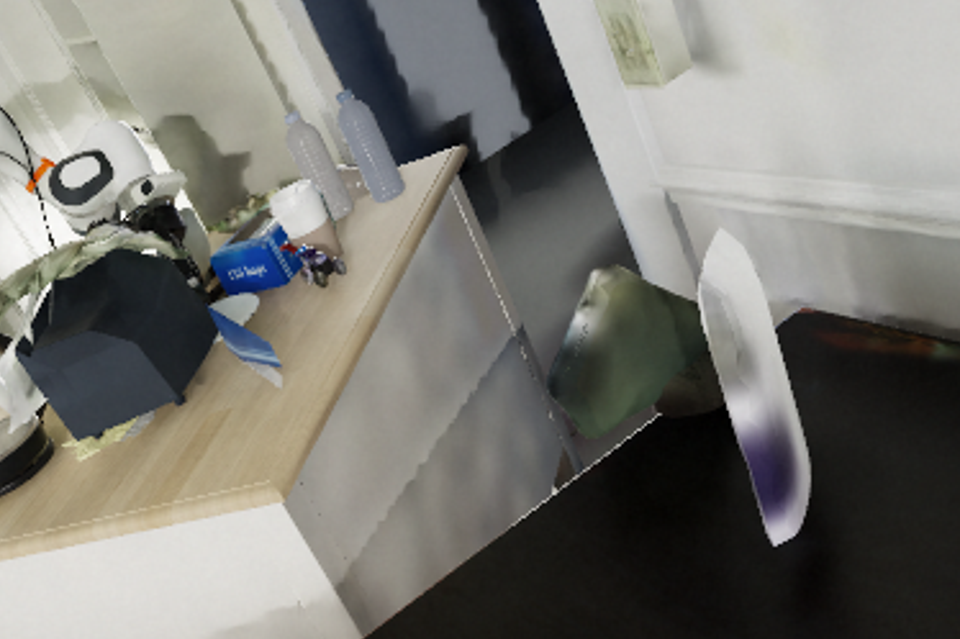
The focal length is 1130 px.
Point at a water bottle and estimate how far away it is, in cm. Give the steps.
Location: (350, 111)
Endpoints: (342, 92), (392, 198)
Apparent size = sqrt((392 - 342)**2 + (198 - 92)**2) = 117 px
Physical size ~ 19.9 cm
Distance = focal length * physical size / apparent size = 1130 * 19.9 / 117 = 192.2 cm
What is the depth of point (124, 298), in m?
1.65
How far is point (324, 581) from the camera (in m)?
1.43
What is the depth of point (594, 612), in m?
1.09
